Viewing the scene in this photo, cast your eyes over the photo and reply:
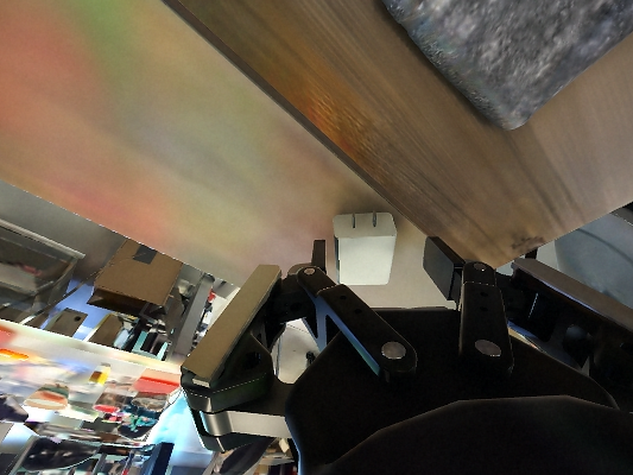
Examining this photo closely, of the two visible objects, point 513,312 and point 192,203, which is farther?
point 192,203

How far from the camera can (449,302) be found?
246 mm

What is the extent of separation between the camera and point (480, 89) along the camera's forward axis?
217 millimetres

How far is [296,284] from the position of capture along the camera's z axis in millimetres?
121

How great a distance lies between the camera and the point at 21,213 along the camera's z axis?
48.09 inches

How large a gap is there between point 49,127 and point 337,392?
0.187m

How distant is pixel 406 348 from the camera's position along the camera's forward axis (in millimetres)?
71

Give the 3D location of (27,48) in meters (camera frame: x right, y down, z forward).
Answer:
(-0.123, -0.081, 0.115)

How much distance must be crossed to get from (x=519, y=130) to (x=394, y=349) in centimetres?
30.1

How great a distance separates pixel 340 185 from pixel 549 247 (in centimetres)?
172.8

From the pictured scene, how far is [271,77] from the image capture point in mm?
233

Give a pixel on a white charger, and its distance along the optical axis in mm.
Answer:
(362, 236), 156 mm

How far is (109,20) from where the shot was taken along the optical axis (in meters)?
0.107

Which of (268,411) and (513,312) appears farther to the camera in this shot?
(513,312)

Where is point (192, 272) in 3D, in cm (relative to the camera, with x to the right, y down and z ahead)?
(-70.2, 20.0, 150.8)

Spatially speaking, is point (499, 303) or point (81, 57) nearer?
point (499, 303)

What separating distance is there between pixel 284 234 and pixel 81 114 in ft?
0.408

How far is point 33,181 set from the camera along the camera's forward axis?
161 mm
